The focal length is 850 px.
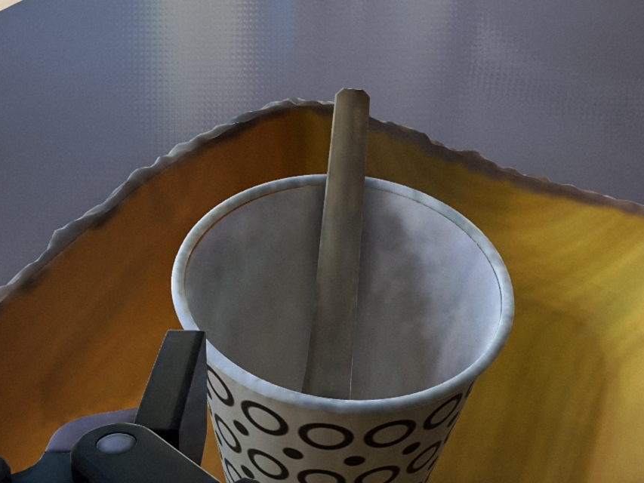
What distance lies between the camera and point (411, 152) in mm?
401

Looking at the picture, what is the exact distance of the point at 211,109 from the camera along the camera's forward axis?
1.683ft

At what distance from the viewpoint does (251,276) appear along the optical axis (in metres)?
0.263

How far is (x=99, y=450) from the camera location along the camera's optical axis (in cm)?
11.0

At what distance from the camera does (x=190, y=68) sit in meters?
0.548

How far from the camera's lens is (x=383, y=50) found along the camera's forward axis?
0.586 meters

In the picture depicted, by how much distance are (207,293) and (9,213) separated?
8.74 inches

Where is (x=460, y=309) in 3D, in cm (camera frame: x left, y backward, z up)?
(-4.1, -25.2, -2.0)

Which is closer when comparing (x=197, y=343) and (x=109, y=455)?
(x=109, y=455)

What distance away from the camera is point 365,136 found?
24.9 centimetres

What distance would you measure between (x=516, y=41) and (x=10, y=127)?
0.349m

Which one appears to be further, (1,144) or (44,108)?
(44,108)

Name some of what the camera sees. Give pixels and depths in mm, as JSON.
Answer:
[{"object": "spoon", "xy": [335, 352], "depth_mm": 259}]

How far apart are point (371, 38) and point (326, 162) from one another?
212 millimetres

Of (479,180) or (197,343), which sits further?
(479,180)

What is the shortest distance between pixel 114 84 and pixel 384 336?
312mm

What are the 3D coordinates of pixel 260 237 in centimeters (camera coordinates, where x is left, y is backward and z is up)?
(1.8, -25.7, 0.1)

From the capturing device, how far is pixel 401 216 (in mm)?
258
